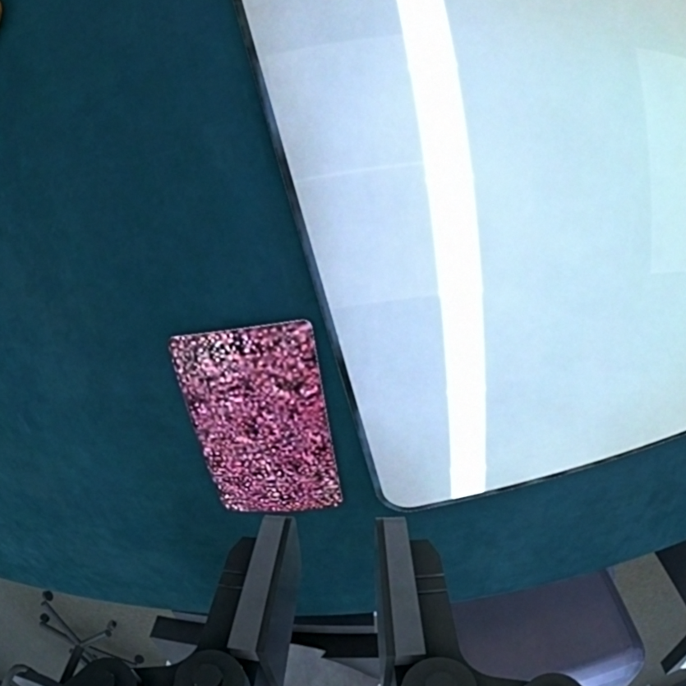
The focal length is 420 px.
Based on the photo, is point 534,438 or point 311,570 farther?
point 311,570

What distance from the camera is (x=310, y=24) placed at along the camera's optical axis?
0.347 feet

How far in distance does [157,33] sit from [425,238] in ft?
0.403

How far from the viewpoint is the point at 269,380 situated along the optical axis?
15.4cm

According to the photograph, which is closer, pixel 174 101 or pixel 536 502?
pixel 174 101

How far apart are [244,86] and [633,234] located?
0.146 m

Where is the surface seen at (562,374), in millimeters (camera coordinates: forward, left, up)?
(146, -85, -11)

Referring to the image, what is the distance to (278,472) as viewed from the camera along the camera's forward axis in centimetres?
17.0

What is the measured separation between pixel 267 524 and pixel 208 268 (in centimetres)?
9.3

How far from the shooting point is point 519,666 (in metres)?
0.266

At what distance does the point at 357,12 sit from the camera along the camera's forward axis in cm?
10.4

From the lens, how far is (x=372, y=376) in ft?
0.490

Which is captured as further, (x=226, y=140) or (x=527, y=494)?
(x=527, y=494)

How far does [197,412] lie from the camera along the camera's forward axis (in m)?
0.162

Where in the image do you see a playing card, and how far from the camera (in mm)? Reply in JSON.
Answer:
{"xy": [220, 375], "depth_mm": 154}

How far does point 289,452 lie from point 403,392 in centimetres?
5.4

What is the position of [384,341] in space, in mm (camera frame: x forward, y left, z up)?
(144, -14, 1)

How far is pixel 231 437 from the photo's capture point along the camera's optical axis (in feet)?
0.539
